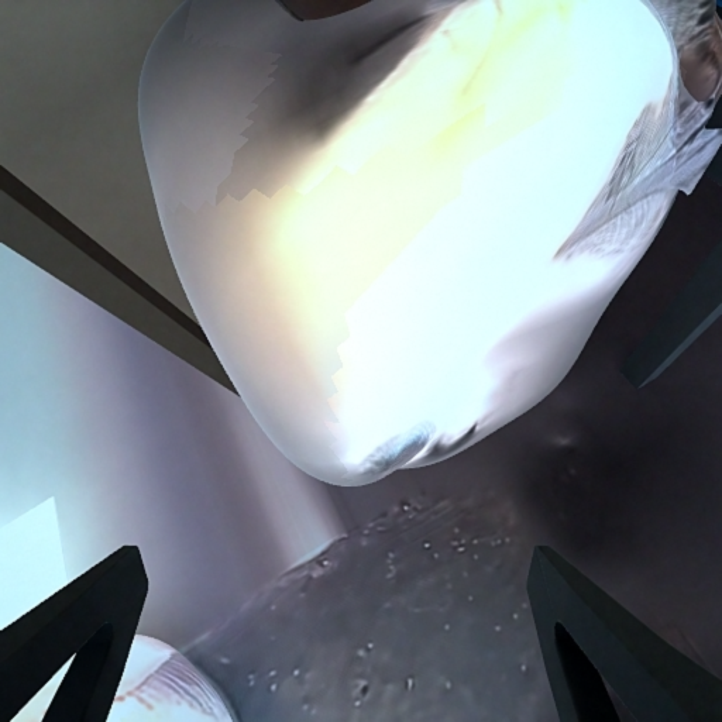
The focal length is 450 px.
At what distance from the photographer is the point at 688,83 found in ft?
1.036

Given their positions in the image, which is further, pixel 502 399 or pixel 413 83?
pixel 502 399

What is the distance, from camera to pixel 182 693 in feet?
2.307

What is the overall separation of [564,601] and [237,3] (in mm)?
460

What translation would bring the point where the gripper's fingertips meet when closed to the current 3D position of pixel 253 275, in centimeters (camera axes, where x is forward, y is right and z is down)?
(16.8, -6.0, -9.9)

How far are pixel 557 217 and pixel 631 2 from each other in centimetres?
12.3

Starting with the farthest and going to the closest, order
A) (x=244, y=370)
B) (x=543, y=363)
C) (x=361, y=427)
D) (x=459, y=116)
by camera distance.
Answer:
(x=543, y=363) → (x=361, y=427) → (x=244, y=370) → (x=459, y=116)

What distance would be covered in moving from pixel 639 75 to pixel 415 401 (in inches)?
10.42

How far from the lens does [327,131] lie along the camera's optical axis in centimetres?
24.5

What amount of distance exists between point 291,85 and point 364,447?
11.24 inches

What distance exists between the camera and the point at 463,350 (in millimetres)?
368

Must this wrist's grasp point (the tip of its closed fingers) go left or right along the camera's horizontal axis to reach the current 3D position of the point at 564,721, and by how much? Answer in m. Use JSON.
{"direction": "right", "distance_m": 0.045}

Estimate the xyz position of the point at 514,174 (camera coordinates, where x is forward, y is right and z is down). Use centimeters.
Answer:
(24.6, 8.4, -10.3)

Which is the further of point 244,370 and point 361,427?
point 361,427

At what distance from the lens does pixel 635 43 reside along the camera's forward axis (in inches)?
9.96

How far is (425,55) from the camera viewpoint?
0.778 feet

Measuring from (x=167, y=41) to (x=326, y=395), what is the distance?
0.333m

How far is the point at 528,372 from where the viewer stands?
580 mm

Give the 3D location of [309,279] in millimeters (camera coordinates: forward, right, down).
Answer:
(261, -30, -47)

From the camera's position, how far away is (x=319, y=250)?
253mm

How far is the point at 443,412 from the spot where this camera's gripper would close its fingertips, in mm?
425

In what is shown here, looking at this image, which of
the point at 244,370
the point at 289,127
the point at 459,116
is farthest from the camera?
the point at 244,370

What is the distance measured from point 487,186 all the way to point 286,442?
27.3 cm

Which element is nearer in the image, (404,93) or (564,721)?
(564,721)

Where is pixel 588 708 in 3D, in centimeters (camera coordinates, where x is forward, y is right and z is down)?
(8.3, 4.2, 6.4)

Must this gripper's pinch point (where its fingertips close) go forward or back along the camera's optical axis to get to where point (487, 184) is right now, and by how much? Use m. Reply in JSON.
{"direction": "forward", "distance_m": 0.140}

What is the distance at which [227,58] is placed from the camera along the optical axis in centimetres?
31.5
